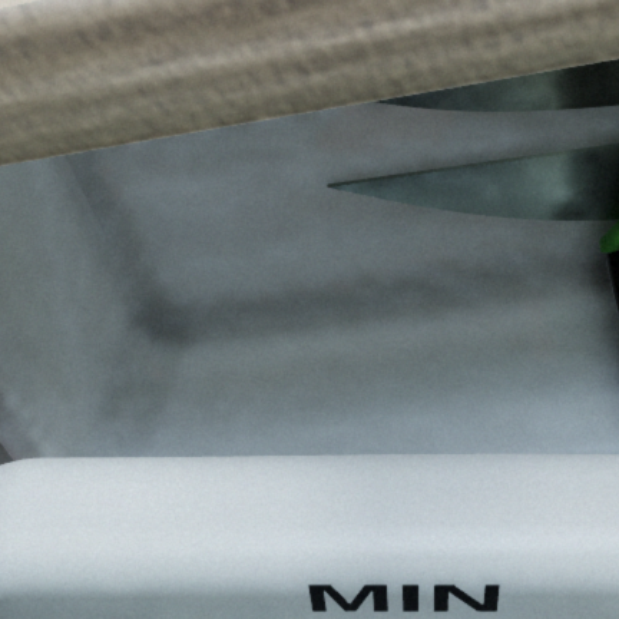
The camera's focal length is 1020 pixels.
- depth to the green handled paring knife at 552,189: 17.7 centimeters.
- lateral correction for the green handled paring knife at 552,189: Right by 2.4 centimeters.
